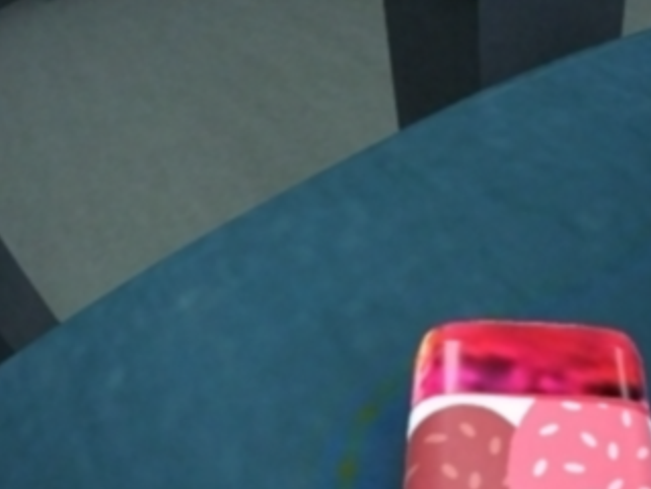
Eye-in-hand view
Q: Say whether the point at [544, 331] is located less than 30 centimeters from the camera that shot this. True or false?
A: True
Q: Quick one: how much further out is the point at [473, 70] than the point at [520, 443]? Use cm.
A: 33.8
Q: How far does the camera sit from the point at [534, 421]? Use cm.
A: 12.1
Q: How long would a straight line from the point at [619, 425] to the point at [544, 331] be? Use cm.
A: 2.7
